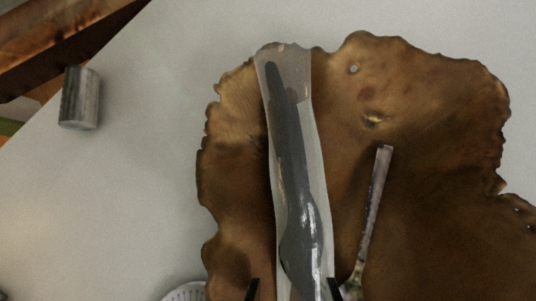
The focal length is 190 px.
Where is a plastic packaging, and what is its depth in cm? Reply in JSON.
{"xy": [295, 157], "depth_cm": 13.5}
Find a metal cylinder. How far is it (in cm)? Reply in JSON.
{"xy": [75, 76], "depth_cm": 24.6}
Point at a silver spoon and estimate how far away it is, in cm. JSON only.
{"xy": [382, 158], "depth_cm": 16.2}
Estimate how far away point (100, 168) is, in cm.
23.9
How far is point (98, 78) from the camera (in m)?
0.268
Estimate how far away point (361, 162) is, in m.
0.174
